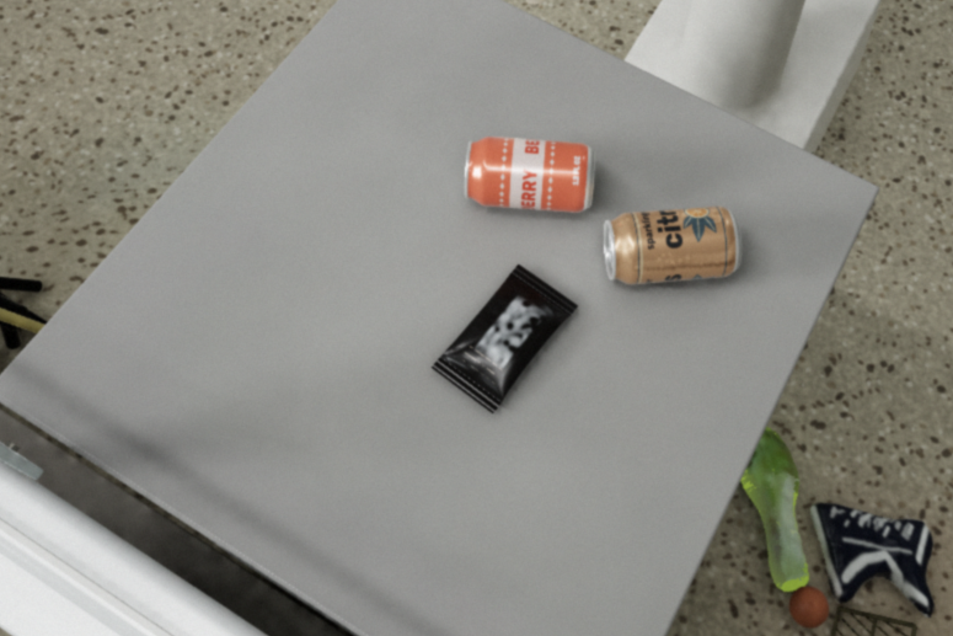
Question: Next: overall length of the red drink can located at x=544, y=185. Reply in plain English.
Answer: Estimated 117 mm.

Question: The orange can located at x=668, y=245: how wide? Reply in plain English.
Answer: I'd put it at 63 mm.

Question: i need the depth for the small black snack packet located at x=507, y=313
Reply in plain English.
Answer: The small black snack packet located at x=507, y=313 sits about 901 mm away.

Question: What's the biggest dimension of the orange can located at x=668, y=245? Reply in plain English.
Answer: Somewhere around 128 mm.

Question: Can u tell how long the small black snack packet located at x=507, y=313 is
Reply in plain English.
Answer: My estimate is 124 mm.

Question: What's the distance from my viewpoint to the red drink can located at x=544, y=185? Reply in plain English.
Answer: Approximately 924 mm.

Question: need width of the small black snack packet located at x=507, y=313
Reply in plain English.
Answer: It's about 63 mm across.

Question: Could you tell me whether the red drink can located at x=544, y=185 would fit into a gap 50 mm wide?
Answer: No.

